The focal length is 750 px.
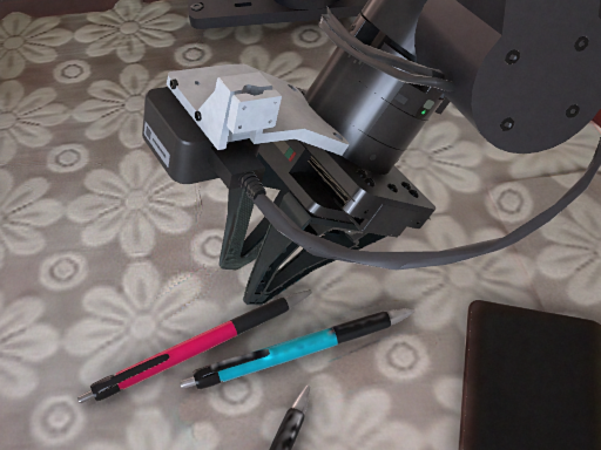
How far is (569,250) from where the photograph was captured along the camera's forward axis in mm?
472

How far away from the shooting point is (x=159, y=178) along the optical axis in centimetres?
52.2

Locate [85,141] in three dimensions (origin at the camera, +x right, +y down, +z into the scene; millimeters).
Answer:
(-157, -61, 549)

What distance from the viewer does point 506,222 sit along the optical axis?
1.603 ft

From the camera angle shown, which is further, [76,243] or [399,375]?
[76,243]

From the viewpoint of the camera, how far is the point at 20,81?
0.595 metres

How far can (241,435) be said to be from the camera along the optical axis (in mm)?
400

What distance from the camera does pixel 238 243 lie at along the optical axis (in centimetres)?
40.9

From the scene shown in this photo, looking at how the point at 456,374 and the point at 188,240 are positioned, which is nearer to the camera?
the point at 456,374

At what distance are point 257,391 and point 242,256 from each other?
0.249ft

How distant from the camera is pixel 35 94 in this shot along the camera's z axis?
1.916 feet

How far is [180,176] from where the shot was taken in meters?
0.319

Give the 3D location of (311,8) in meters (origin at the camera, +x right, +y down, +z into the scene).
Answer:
(0.009, -0.175, 0.607)

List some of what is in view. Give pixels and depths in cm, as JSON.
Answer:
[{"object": "red pen", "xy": [201, 340], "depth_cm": 42.7}]

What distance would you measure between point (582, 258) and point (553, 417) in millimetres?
118

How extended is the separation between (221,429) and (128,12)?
39.9cm

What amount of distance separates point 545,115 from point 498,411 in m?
0.182

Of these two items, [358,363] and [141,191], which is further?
[141,191]
